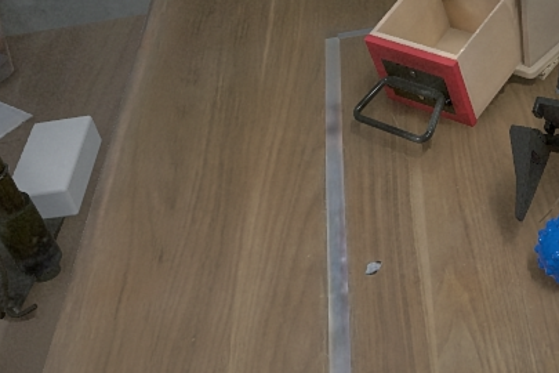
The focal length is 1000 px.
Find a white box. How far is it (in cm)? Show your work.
Pixel: (51, 148)
Edges: (22, 152), (90, 174)
Span in the image = sqrt((90 - 22)^2 + (174 - 152)^2) = 71 px
Physical span ≈ 8.3 cm
Depth = focal length * physical span / span in the image = 1000 * 8.3 / 71 = 116.9 cm
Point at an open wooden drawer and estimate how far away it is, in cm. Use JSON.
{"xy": [452, 46], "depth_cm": 111.8}
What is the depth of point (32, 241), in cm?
102.0
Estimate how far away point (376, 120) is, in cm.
103.1
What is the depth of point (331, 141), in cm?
106.2
